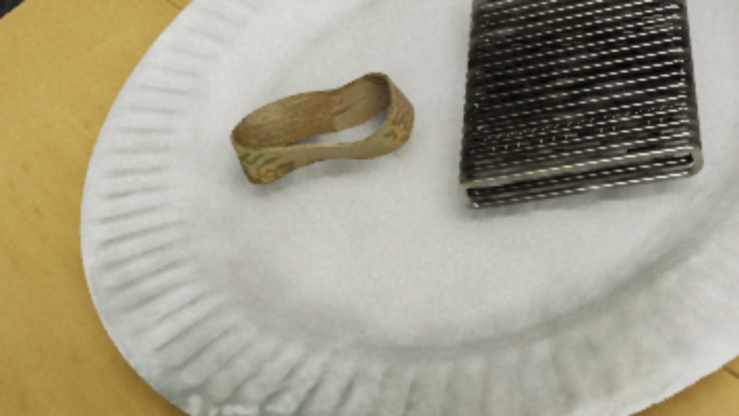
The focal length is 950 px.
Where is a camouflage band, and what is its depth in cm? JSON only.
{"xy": [253, 129], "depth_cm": 27.1}
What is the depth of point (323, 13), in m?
0.312
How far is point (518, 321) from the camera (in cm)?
22.6
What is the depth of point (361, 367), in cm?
22.1
